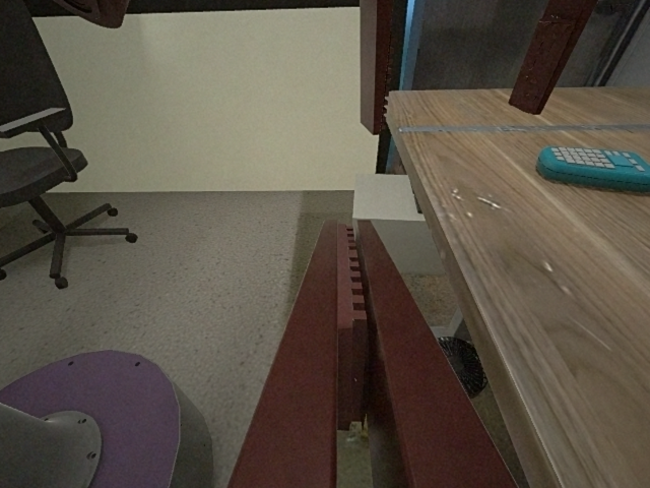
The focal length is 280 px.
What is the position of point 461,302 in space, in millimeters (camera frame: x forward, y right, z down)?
(203, 98, 42)

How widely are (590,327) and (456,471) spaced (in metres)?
0.209

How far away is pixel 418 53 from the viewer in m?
1.528

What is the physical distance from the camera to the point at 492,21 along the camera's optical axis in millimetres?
1434

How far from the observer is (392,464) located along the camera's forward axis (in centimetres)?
2.5

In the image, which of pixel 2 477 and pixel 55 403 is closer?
pixel 2 477

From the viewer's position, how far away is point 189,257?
1.484 metres

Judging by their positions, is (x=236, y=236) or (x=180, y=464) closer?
(x=180, y=464)

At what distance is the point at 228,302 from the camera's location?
4.135 feet

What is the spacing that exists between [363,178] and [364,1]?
133.4 cm

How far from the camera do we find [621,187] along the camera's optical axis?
0.269 m

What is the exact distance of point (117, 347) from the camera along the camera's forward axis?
1112 millimetres

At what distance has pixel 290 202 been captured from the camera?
1851 millimetres

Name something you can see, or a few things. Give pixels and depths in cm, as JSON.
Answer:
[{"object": "teal handheld gadget", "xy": [584, 170], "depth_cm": 27.2}]

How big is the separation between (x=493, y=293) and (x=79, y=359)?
982 mm

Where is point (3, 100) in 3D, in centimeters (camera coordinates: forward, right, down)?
(127.2, -144.9, -64.8)

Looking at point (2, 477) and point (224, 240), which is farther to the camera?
point (224, 240)

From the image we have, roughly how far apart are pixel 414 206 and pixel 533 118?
803 millimetres
